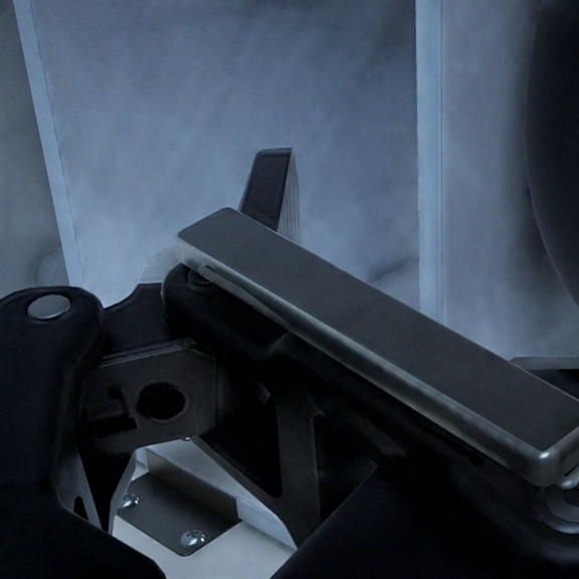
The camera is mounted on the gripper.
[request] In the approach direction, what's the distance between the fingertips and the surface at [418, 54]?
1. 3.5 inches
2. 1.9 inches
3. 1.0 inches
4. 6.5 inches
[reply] 3
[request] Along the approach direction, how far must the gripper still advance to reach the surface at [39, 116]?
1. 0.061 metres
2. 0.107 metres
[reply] 2
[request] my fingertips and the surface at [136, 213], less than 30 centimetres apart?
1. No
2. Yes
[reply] 2
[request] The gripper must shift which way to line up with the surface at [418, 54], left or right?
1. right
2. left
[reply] 2
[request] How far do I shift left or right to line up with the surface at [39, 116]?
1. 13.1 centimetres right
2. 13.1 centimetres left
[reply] 2
